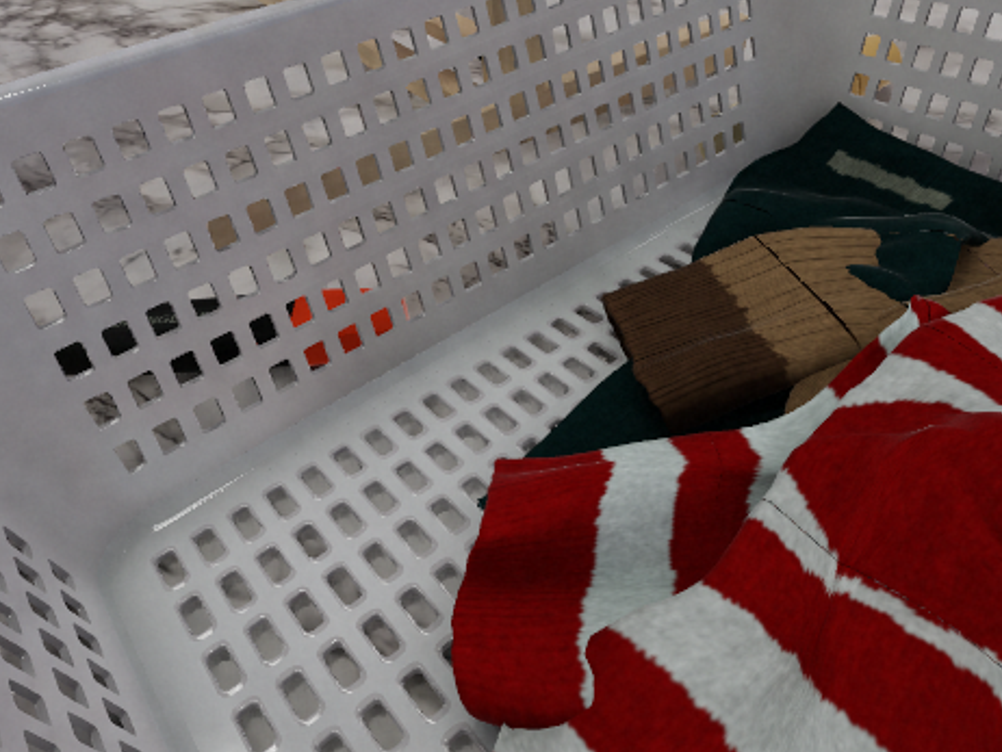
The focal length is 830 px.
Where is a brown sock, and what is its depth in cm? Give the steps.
Pixel: (801, 302)
Opposite edges: (635, 376), (869, 286)
Apparent size = √((869 - 635)² + (376 - 286)²) = 251 px
Physical size ≈ 6.7 cm
Depth = focal length × physical size / apparent size = 830 × 6.7 / 251 = 22.2 cm
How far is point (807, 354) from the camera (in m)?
0.199
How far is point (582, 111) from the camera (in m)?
0.262
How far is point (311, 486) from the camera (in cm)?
21.7
